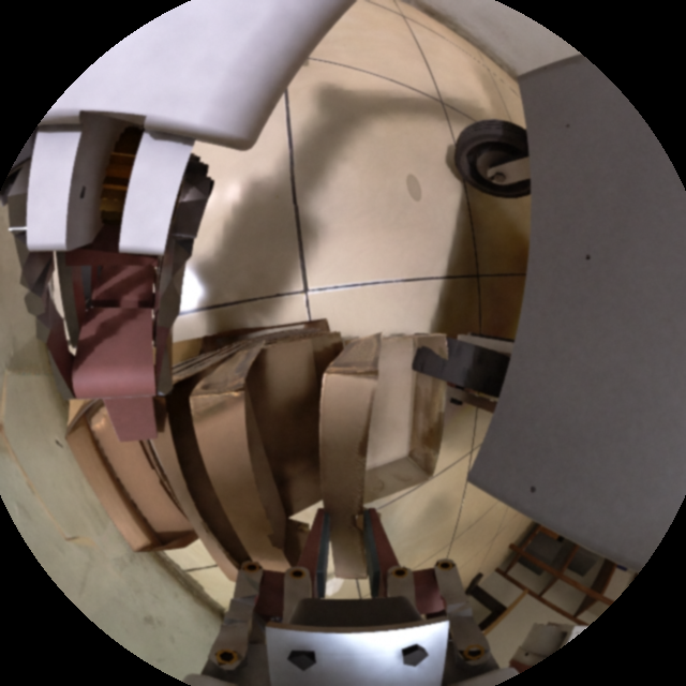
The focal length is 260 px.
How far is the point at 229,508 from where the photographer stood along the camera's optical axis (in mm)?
105

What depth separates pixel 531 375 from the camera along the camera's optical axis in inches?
5.97

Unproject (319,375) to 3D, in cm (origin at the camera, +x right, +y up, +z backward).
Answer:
(-2.6, -3.6, -28.5)

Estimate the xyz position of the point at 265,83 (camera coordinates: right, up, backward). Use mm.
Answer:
(-9, 30, -18)

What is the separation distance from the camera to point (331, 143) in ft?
0.924

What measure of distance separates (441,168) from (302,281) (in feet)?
1.118

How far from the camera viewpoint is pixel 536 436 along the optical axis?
5.28 inches

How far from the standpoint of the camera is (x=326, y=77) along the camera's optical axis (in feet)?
0.831

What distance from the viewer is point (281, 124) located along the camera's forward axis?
24.7 centimetres

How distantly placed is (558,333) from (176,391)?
10.19 inches

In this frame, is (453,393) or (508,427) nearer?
(508,427)

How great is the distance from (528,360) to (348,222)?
26.5 cm

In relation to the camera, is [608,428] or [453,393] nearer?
[608,428]

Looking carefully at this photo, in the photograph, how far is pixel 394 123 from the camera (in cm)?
31.9

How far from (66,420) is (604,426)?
1.572 feet

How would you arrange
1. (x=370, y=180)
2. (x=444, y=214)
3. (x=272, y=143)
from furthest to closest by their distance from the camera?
(x=444, y=214) > (x=370, y=180) > (x=272, y=143)

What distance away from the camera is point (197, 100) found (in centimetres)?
1.5
